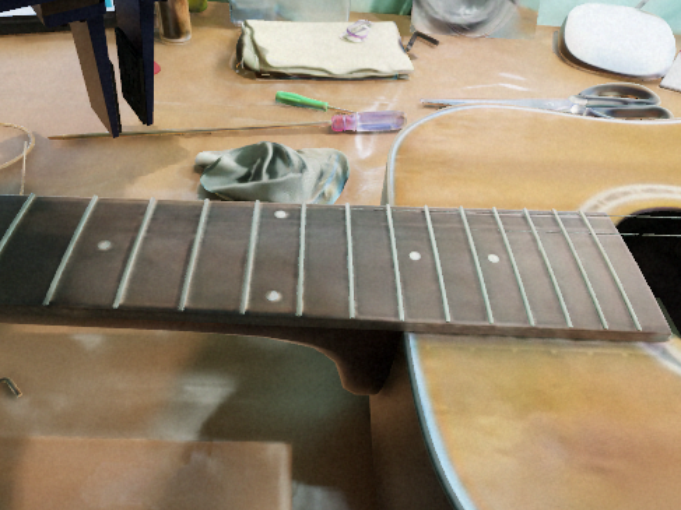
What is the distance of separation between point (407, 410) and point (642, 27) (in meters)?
0.50

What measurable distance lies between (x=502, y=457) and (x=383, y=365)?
0.06m

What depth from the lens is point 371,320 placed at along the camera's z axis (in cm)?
17.2

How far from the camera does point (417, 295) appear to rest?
179 millimetres

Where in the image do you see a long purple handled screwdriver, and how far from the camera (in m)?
(382, 120), 0.410 m

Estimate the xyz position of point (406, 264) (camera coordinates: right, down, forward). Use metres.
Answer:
(0.022, 0.003, 0.188)

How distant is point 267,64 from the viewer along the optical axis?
44.8cm

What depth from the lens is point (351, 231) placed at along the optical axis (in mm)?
197

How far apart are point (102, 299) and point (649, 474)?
0.16 meters

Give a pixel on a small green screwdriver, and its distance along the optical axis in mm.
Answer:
(301, 99), 430 mm

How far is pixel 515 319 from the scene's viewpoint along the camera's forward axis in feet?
0.58

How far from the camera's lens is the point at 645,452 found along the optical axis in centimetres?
15.4

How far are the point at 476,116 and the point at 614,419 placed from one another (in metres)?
0.16

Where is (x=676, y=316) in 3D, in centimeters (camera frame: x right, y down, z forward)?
(18.6, 3.4, 30.7)

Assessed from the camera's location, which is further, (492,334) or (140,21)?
(140,21)

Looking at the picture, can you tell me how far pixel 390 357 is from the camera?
19.0cm

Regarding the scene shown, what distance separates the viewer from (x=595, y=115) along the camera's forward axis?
1.444 feet

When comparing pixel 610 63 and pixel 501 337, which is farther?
pixel 610 63

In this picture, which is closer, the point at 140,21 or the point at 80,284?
the point at 80,284
